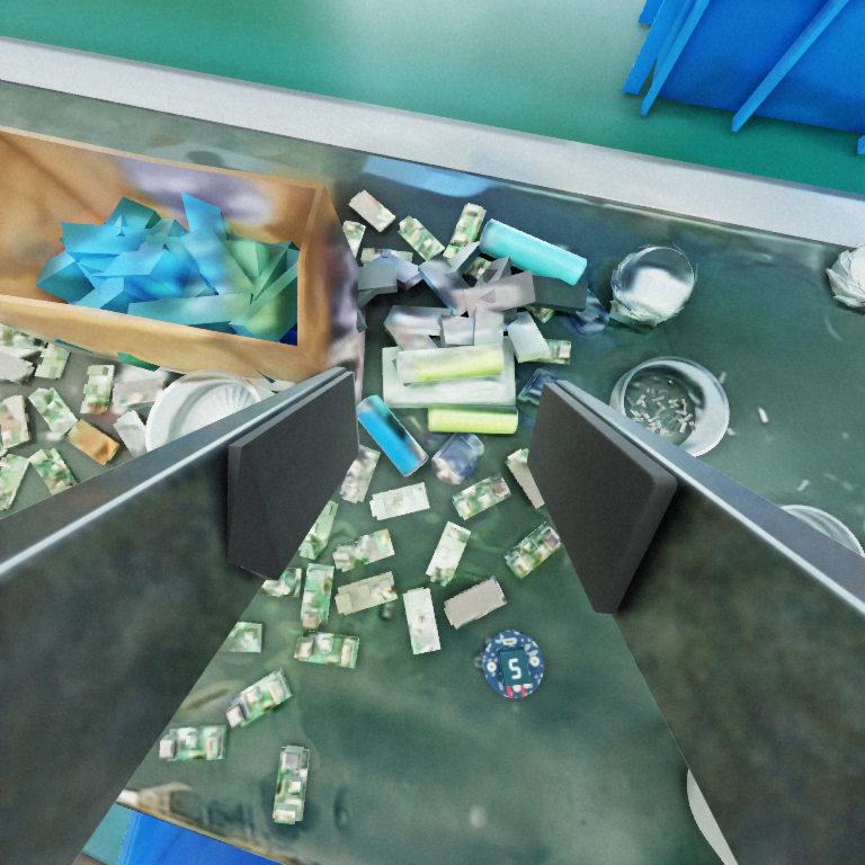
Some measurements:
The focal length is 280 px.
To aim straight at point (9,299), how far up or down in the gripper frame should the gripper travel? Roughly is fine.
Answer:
Target offset 4 centimeters up.
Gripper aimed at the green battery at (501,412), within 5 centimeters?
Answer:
Yes
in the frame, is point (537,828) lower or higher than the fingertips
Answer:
In the frame, point (537,828) appears lower than the fingertips.
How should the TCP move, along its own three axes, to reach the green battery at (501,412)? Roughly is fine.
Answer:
Move 3 centimeters right, 2 centimeters down and 6 centimeters forward.
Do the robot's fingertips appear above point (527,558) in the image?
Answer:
Yes.
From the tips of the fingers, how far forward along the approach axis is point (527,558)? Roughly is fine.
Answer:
Looks like 3 centimeters.
